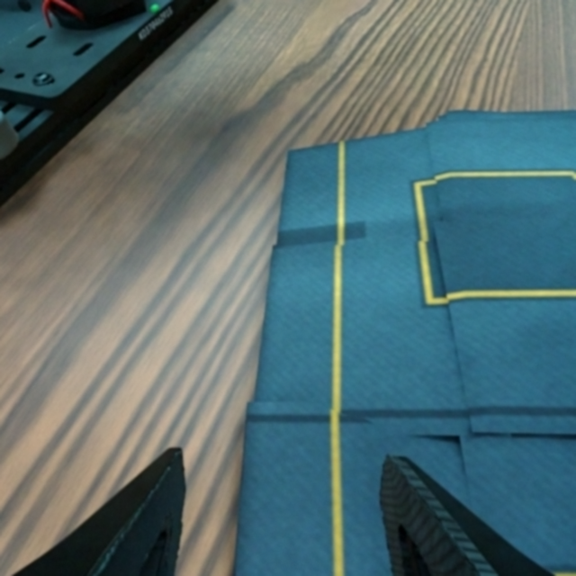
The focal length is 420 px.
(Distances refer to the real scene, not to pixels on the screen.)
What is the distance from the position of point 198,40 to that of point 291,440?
30.0cm

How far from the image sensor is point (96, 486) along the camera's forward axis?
0.140 meters

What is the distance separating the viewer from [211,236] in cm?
20.0

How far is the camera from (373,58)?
0.281 meters

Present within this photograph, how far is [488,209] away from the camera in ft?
0.554

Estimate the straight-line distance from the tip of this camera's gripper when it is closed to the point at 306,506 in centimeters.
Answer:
4.5

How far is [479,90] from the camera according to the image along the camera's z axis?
25.3 cm

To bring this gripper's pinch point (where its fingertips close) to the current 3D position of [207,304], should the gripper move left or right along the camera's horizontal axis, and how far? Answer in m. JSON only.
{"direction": "left", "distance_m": 0.035}

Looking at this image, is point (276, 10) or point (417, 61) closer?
point (417, 61)

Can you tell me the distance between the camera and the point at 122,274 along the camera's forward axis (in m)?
0.190

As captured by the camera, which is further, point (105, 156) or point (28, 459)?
point (105, 156)

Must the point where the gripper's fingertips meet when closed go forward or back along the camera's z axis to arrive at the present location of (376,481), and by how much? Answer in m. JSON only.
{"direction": "forward", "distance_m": 0.038}

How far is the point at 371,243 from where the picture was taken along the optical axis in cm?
17.5

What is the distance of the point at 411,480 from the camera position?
7.4 cm

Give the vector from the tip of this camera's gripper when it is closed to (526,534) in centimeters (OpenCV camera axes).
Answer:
(6.5, 2.8, 2.7)

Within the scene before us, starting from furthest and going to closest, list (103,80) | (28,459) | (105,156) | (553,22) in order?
(553,22) → (103,80) → (105,156) → (28,459)

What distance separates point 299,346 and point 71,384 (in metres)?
0.089

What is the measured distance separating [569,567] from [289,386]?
92mm

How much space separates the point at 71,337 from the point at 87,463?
0.175 ft

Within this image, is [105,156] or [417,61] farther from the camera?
[417,61]

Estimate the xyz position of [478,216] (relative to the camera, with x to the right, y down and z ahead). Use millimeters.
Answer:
(76, -28, 167)

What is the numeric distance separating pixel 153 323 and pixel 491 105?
22.3cm

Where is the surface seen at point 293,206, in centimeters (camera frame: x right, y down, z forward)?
(0.3, -3.9, 19.9)

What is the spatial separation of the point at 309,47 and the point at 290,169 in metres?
0.136

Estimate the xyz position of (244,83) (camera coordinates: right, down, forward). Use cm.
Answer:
(-2.9, -13.4, 27.4)

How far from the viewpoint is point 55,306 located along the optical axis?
18.2 cm

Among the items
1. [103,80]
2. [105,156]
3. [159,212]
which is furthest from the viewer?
[103,80]
